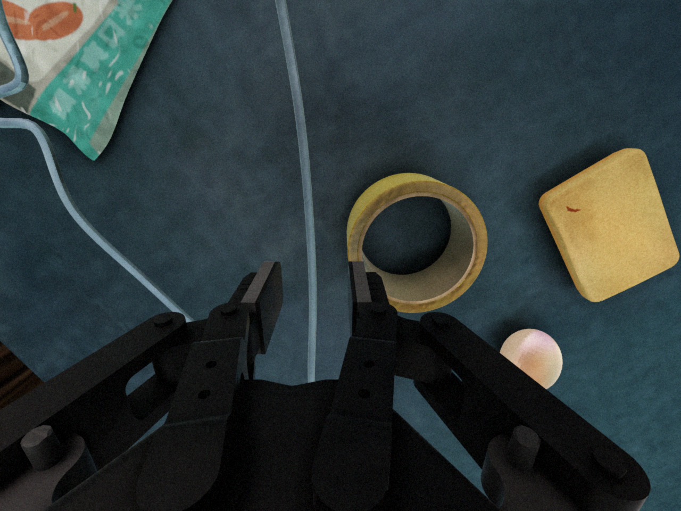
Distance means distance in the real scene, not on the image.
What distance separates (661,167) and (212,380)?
36.8 cm

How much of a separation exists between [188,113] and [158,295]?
158 mm

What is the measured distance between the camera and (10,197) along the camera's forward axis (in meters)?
0.282

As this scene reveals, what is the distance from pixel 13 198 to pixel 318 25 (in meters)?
0.292

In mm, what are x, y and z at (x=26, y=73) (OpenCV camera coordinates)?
(-134, -78, 142)

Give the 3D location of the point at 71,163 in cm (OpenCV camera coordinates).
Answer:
(-22.2, -7.6, 27.3)

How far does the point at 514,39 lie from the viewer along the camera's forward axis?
0.794ft

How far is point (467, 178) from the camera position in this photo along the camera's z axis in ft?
0.905

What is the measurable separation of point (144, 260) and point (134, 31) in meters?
0.179

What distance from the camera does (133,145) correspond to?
0.268 metres

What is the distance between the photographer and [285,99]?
0.256m

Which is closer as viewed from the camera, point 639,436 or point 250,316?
point 250,316

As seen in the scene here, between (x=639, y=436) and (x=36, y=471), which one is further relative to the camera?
(x=639, y=436)

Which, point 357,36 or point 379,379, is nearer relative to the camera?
point 379,379

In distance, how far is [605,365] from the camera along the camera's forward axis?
339 mm

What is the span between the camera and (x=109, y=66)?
0.771 feet

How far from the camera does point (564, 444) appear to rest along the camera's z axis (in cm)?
6.4

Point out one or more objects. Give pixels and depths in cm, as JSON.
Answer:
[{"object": "yellow tape roll", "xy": [449, 283], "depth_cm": 25.7}, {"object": "yellow sponge", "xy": [597, 229], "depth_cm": 26.1}, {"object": "light blue clothes hanger", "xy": [312, 268], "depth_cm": 17.5}]
